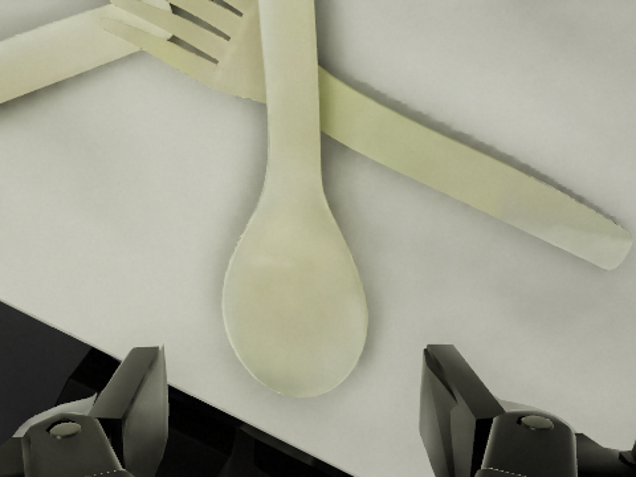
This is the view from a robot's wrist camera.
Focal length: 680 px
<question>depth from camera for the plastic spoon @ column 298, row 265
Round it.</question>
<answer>0.18 m.</answer>
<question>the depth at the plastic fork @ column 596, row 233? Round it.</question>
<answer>0.18 m.</answer>
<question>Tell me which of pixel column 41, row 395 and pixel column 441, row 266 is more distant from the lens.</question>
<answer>Pixel column 41, row 395.</answer>
